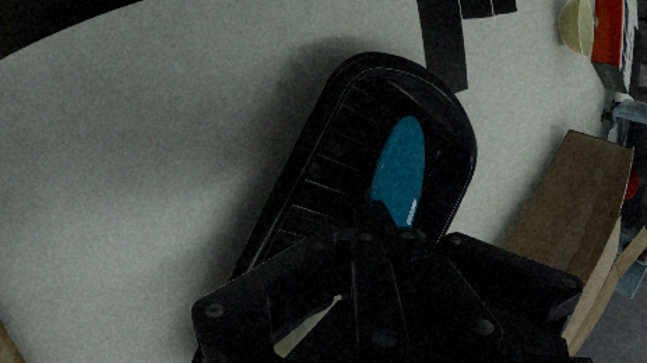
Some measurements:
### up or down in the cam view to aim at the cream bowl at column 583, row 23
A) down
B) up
B)

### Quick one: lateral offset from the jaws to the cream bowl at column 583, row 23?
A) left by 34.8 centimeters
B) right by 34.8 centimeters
B)

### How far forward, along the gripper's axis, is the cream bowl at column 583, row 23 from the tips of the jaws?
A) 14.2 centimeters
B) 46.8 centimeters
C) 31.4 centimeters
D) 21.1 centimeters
D)

